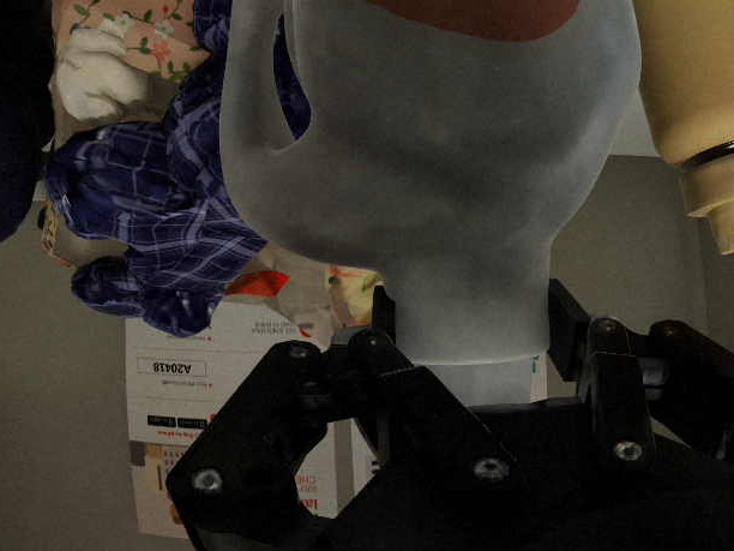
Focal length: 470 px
Is point column 510, row 102 or point column 422, row 241 the nearer one? Reply in plain English.
Point column 510, row 102, it seems.
Along the viewing direction, how far away is the white laundry detergent bottle at pixel column 498, row 34? Reply in plain English.
About 11.8 centimeters from the camera.
Judging by depth only, is point column 40, row 275 nearer to the viewer than point column 194, row 312?
no
Would point column 489, row 537 be more than 12 centimeters from the camera in this shot?
no
Let me know the depth of point column 398, row 334. Reply in plain English.
It's roughly 14.9 centimeters from the lens.
From the camera, how far is point column 344, row 95? Reply in plain English.
Somewhere near 13.8 centimeters.
